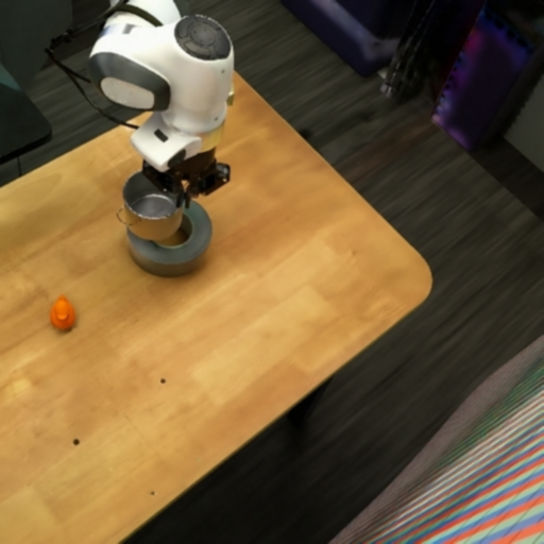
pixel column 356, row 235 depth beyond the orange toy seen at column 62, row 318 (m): 0.22
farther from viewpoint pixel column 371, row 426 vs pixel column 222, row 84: pixel column 371, row 426
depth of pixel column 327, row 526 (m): 1.96
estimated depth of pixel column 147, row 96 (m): 1.03
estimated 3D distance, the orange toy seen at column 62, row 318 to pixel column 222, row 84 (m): 0.46
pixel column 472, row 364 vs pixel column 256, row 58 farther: pixel column 256, row 58
